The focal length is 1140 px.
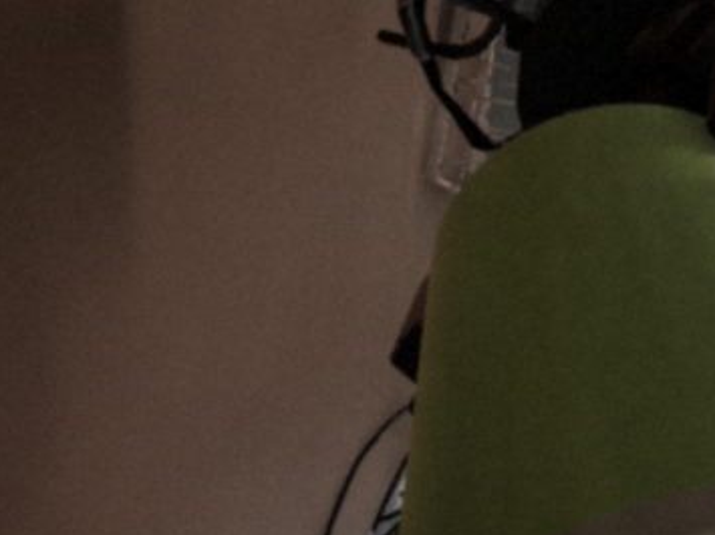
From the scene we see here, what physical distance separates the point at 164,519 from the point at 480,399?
21.36 inches

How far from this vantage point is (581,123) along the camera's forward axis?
0.159m

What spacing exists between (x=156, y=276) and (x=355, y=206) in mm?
293

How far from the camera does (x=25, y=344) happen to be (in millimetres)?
486

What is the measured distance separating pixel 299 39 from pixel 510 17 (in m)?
0.415

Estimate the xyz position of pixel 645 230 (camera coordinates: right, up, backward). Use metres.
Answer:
(0.033, 0.004, -0.130)

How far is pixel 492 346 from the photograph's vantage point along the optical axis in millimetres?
127

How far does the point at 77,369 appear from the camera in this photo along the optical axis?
0.527m

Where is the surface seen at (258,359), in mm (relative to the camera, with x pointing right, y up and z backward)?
(-61, -57, -726)

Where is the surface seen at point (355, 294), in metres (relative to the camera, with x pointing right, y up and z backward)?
(-0.001, -0.021, -0.888)

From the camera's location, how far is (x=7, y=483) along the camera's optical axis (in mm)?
491

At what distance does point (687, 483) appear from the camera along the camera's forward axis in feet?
0.308

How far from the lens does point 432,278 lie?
165 millimetres

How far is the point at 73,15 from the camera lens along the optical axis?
47.8 cm

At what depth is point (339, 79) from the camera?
0.777 m
